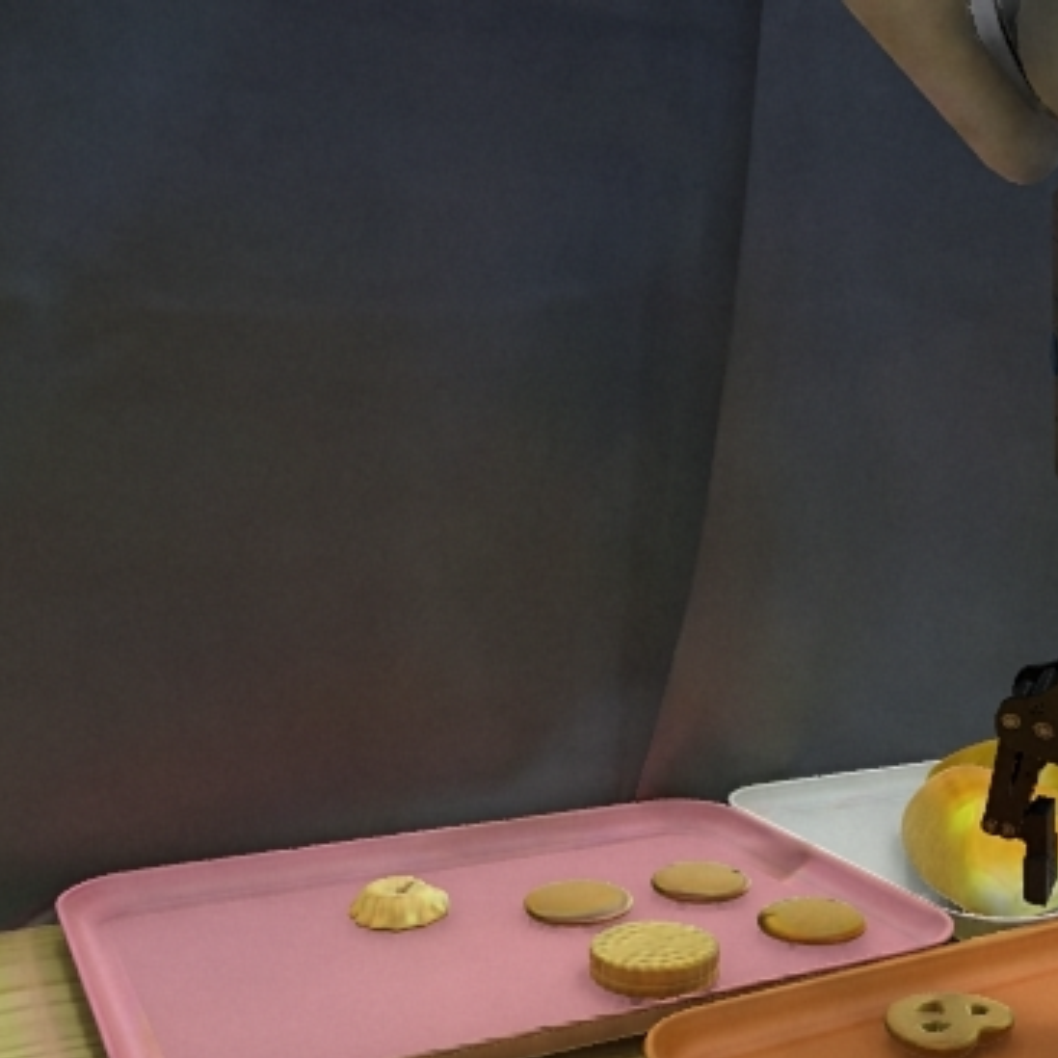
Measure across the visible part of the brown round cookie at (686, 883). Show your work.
True size ≈ 4.3 cm
Edge pixels: (651, 883), (750, 883)
Apparent size = 750 - 651 = 99 px
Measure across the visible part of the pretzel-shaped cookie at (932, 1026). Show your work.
True size ≈ 4.4 cm
Edge pixels: (884, 1026), (1014, 1026)
Apparent size = 1014 - 884 = 130 px
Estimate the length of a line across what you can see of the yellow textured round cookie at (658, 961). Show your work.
True size ≈ 4.7 cm
Edge pixels: (589, 961), (719, 961)
Apparent size = 719 - 589 = 130 px
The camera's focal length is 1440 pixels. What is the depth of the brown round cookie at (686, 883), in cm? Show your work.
Distance = focal length * true size / apparent size = 1440 * 4.3 / 99 = 62.5 cm
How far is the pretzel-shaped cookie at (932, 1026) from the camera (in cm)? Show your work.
Distance = focal length * true size / apparent size = 1440 * 4.4 / 130 = 48.7 cm
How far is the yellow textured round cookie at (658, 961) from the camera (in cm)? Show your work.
Distance = focal length * true size / apparent size = 1440 * 4.7 / 130 = 52.1 cm
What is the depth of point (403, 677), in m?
0.647
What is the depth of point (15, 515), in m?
0.542
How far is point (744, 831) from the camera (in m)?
0.680
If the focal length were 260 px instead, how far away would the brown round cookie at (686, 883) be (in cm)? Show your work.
Distance = focal length * true size / apparent size = 260 * 4.3 / 99 = 11.3 cm
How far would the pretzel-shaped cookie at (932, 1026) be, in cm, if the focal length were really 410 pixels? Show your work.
Distance = focal length * true size / apparent size = 410 * 4.4 / 130 = 13.9 cm
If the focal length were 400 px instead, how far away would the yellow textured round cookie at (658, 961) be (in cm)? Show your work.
Distance = focal length * true size / apparent size = 400 * 4.7 / 130 = 14.5 cm
